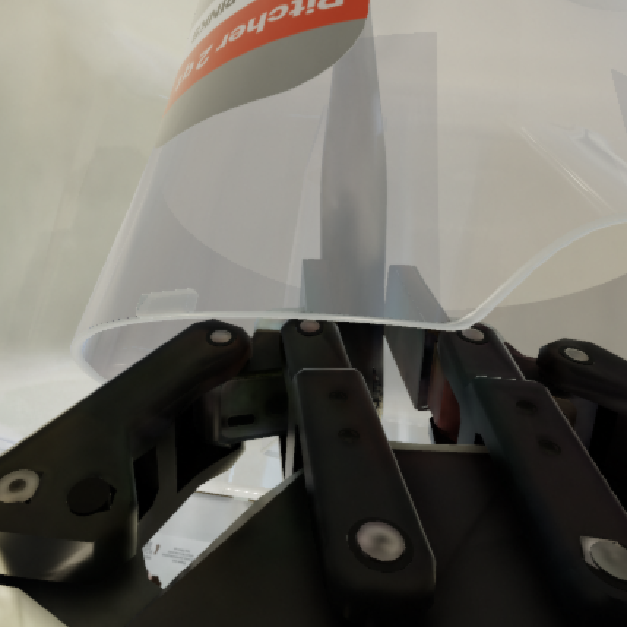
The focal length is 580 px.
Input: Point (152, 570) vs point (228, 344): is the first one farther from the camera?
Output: yep
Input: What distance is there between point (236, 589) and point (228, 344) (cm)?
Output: 4.8
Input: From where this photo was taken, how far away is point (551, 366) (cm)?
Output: 12.5
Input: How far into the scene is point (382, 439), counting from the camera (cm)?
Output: 9.0
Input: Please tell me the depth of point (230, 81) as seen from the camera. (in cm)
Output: 8.7
